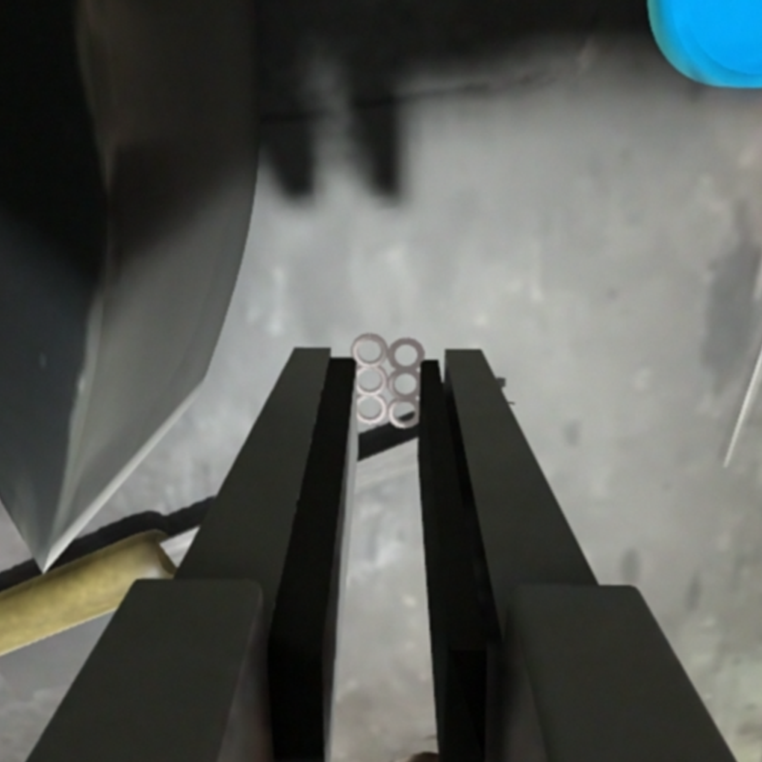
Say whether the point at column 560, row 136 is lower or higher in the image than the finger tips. Higher
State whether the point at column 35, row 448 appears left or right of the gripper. Left
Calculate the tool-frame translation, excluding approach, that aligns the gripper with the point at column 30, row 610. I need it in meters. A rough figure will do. Left by 0.07 m, then down by 0.07 m
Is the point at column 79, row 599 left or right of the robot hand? Left
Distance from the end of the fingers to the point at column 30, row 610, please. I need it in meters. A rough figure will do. 0.11 m
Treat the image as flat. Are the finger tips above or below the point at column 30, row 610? Above
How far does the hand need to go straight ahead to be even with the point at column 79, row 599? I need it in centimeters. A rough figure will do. 4 cm
